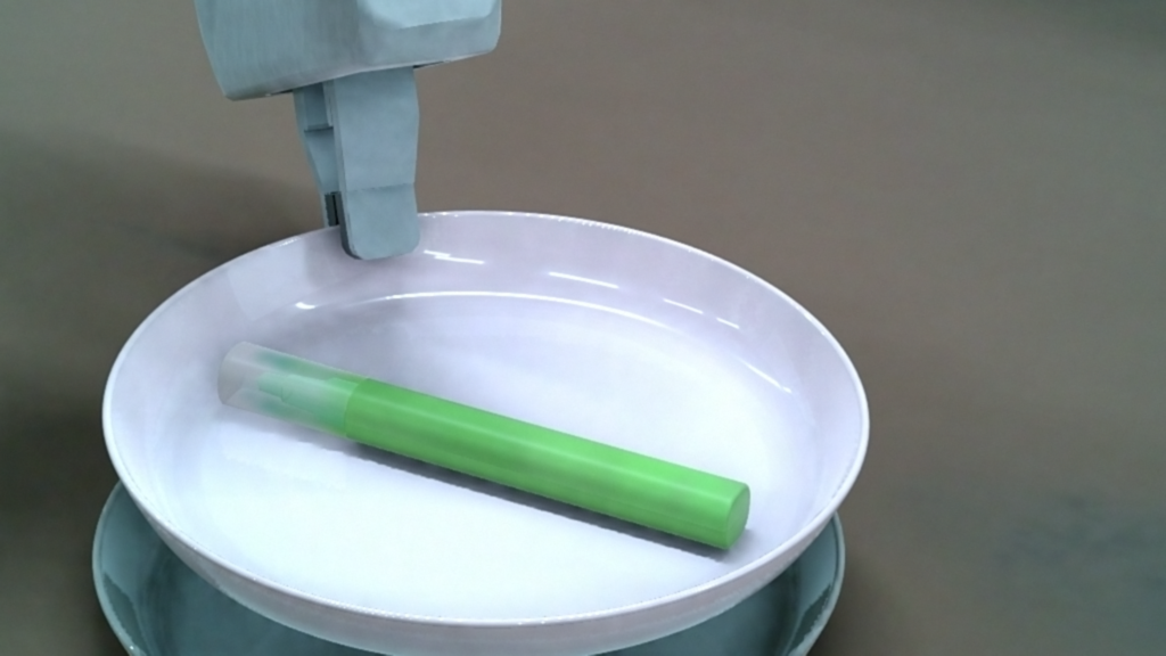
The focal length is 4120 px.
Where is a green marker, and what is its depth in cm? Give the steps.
Location: (671, 503)
Edge pixels: (347, 405), (746, 519)
Apparent size = sqrt((746 - 347)^2 + (519 - 405)^2) = 415 px
Real size: about 10.3 cm
Depth = focal length * real size / apparent size = 4120 * 10.3 / 415 = 102.3 cm
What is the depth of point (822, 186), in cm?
121.5
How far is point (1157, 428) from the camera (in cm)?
110.3
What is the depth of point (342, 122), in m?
1.04
